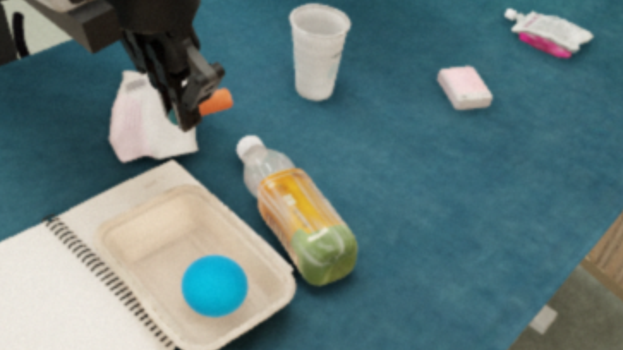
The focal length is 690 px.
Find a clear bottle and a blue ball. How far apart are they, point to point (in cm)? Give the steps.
Clear bottle: pixel (326, 259), depth ~ 68.3 cm
Blue ball: pixel (225, 289), depth ~ 63.2 cm
Gap across the image ~ 9.1 cm
Depth gap = 68.3 - 63.2 = 5.1 cm
Distance = sqrt(gap across the image**2 + depth gap**2) = sqrt(9.1**2 + 5.1**2) = 10.4 cm
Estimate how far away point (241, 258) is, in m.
0.706
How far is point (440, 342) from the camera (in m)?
0.701
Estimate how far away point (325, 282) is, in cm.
70.9
